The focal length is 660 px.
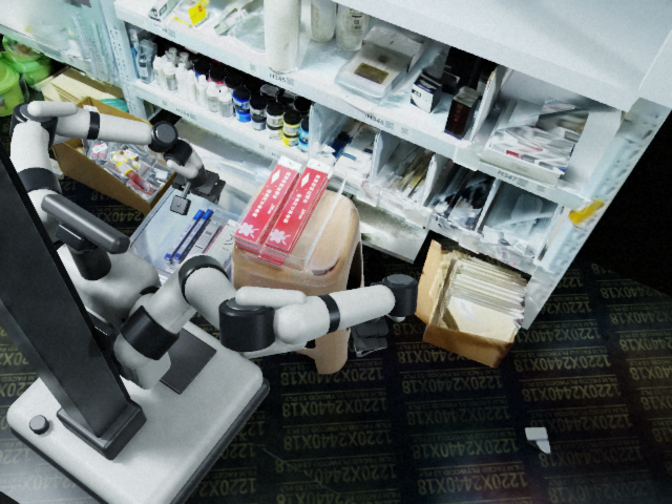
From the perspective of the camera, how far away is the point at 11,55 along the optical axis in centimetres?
237.5

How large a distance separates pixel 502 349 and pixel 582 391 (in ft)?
0.965

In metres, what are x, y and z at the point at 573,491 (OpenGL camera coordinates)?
(0.644, -0.650, -1.776)

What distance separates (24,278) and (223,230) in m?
1.065

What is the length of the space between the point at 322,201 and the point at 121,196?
0.853 m

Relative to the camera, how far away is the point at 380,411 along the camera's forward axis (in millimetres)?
1871

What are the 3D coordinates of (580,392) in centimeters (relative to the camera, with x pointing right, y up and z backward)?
(72.3, -41.5, -194.4)

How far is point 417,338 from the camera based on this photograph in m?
2.011

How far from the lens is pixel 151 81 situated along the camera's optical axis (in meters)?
2.114

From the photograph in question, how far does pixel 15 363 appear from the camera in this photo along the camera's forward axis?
188.3cm

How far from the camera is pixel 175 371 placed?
5.534ft

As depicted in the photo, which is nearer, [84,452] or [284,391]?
[84,452]

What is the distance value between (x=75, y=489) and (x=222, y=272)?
899 millimetres

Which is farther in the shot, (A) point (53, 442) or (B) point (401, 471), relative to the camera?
(B) point (401, 471)

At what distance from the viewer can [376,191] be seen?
1.913 metres

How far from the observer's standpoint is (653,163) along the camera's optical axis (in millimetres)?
2502

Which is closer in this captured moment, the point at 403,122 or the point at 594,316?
the point at 403,122
